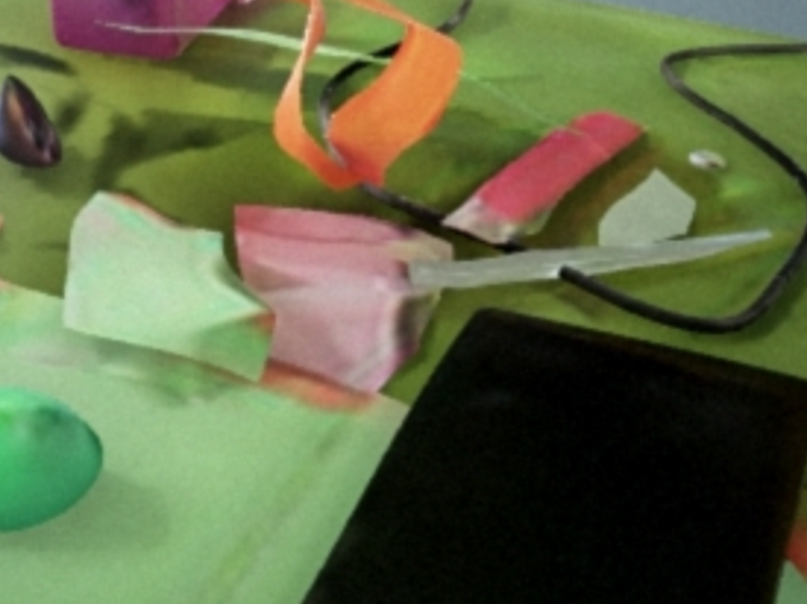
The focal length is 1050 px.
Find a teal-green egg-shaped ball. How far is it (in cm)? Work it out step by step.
Position in the image: (39, 464)
Edges: (17, 387), (17, 529)
Size in pixels = 529 - 387 = 142 px
Real size ≈ 2.6 cm
Depth = focal length · real size / size in pixels = 1050 · 2.6 / 142 = 19.2 cm
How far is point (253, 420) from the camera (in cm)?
23.3
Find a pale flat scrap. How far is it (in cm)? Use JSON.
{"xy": [641, 209], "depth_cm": 33.2}
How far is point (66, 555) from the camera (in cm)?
19.4
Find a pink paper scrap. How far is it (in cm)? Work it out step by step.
Position in the image: (368, 332)
Edges: (240, 263), (429, 319)
Size in pixels = √((429 - 240)² + (319 - 263)²) = 197 px
Real size ≈ 5.2 cm
Depth = focal length · real size / size in pixels = 1050 · 5.2 / 197 = 27.7 cm
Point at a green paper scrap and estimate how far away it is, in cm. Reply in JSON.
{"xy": [145, 274], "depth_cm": 27.1}
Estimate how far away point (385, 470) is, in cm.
21.6
